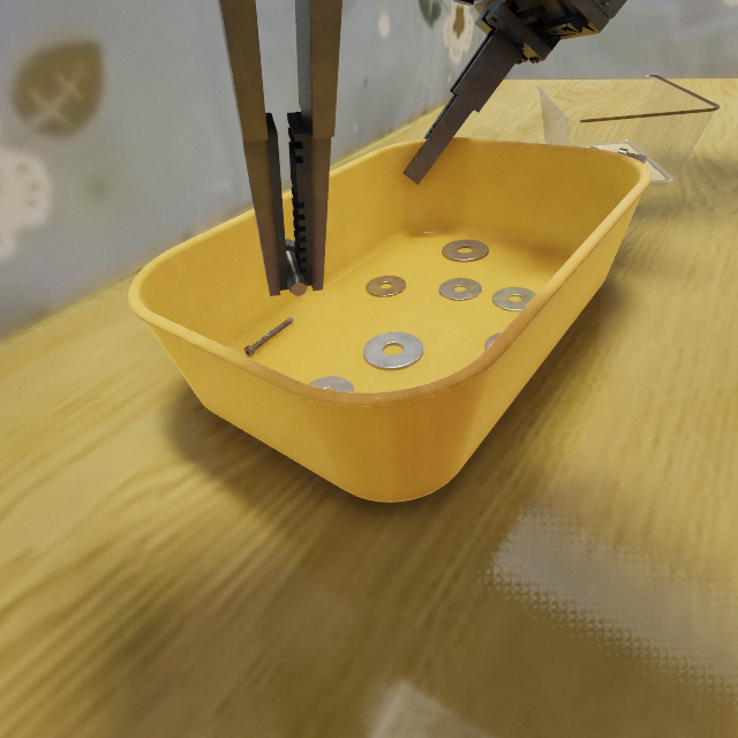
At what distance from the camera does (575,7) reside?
0.736ft

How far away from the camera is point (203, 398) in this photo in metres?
0.218

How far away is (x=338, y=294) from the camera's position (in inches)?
11.87

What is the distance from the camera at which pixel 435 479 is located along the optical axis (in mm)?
174

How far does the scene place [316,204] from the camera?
146 mm

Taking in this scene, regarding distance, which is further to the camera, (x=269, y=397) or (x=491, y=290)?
(x=491, y=290)

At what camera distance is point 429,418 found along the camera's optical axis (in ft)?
0.479

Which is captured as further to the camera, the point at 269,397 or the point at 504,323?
the point at 504,323

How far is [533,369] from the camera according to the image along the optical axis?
0.216m

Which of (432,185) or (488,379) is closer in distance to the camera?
(488,379)

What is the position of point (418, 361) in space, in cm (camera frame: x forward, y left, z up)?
(24.3, -2.4, 0.4)

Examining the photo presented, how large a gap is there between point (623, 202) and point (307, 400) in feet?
0.557

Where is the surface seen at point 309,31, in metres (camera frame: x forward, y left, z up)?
(0.109, 0.013, 0.074)

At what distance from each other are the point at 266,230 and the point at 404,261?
18.9 centimetres

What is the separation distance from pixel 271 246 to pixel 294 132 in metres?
0.035

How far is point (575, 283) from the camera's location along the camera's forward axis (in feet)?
0.665

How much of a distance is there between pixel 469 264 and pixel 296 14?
211 mm
